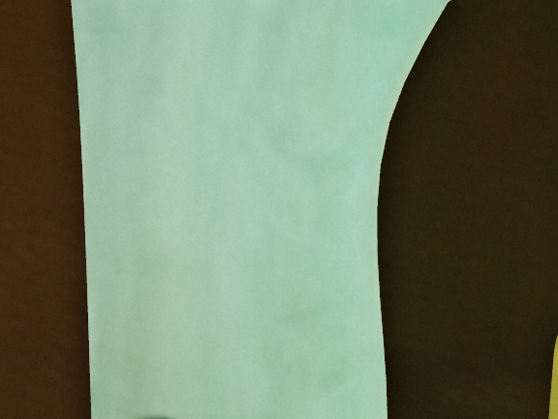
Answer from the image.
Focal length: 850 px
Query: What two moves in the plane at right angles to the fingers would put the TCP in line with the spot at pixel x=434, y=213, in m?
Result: Right by 0.019 m, up by 0.002 m.
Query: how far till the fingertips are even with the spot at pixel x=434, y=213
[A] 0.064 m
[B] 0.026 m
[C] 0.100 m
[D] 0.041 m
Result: [D]
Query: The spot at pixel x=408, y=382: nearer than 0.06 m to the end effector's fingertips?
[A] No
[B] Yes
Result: [B]
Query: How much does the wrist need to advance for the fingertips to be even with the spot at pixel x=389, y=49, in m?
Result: 0.009 m.
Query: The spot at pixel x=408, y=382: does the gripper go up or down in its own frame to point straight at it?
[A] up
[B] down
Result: [B]
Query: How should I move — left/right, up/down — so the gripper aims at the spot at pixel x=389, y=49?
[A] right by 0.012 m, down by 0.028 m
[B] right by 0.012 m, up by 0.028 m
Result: [B]
